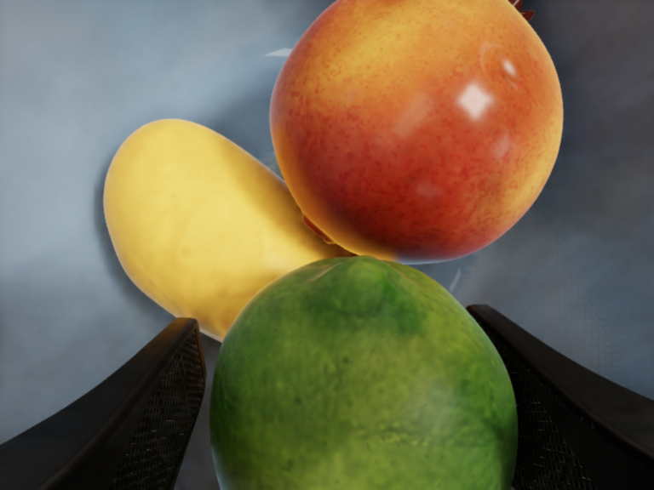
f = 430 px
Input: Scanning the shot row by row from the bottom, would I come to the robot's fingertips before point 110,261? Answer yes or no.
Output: Yes.
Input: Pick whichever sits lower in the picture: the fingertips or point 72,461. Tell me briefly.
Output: Point 72,461 is lower in the picture.
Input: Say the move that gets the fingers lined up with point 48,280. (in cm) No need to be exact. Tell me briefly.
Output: Roughly 9 cm to the left and 1 cm up.
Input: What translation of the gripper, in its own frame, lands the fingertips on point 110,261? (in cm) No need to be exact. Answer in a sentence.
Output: I'd say 8 cm to the left, 0 cm up and 4 cm forward.
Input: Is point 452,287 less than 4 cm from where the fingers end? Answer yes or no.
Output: no
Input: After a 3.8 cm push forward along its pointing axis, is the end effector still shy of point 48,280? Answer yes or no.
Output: no
